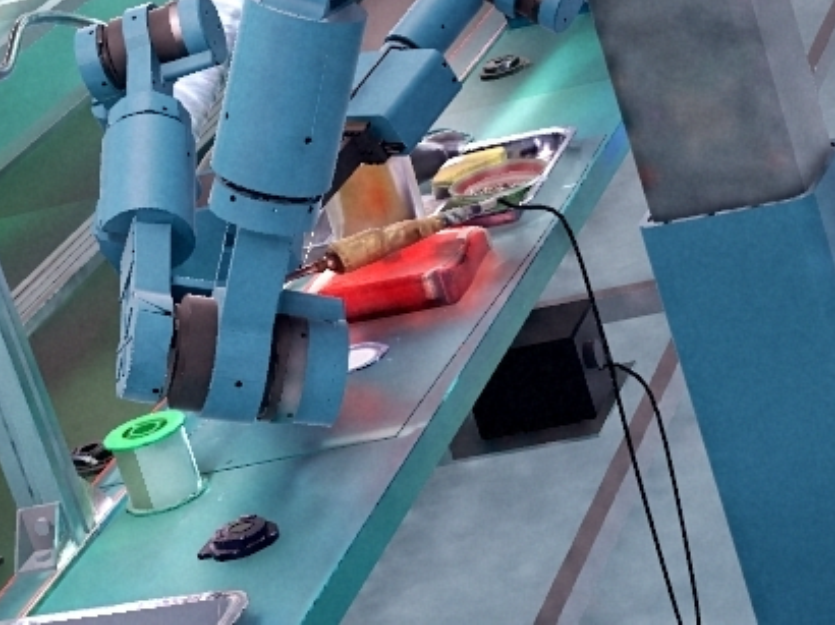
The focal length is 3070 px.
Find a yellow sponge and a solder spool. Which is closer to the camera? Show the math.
Yellow sponge: pixel (459, 163), depth ≈ 293.4 cm
Solder spool: pixel (176, 479), depth ≈ 231.7 cm
Comparison: 231.7 < 293.4
Closer to the camera: solder spool
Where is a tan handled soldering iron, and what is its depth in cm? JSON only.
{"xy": [365, 253], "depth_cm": 263.6}
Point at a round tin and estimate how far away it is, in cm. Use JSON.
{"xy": [481, 180], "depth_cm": 290.5}
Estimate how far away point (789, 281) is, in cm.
232.4
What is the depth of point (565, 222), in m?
2.734
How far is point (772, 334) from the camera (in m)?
2.343
